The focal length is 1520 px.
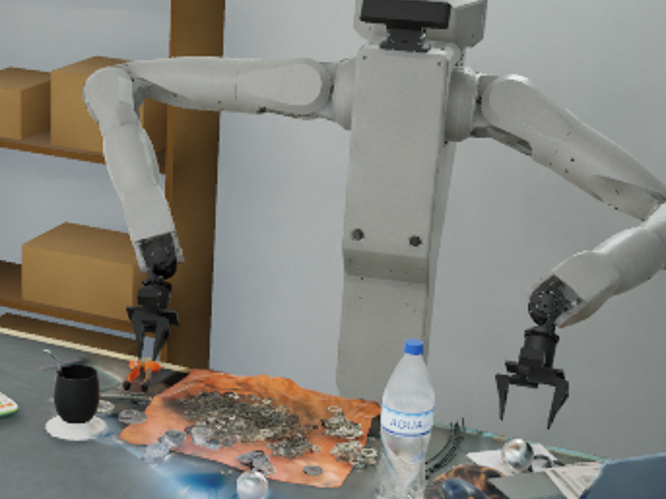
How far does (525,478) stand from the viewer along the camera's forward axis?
8.528ft

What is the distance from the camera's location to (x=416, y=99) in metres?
3.084

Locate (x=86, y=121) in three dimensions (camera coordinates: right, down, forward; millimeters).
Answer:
(-707, -368, 4343)

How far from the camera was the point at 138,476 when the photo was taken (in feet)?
8.385

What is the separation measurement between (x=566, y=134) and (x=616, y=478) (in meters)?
0.977

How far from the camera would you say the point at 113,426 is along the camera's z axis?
2739 mm

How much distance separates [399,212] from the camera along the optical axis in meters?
3.160

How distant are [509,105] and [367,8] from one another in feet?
1.180

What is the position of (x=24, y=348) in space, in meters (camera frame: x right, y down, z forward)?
(-0.630, 0.201, 3.059)

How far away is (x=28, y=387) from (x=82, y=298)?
164.9 centimetres

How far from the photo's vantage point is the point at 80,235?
4.649 metres

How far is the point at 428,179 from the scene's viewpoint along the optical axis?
10.262 ft

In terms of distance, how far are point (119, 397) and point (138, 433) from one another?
0.145m

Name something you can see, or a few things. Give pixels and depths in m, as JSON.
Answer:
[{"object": "orange cloth", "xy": [307, 408], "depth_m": 2.875}]

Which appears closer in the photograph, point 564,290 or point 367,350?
point 564,290

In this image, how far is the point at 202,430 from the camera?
269.7 centimetres
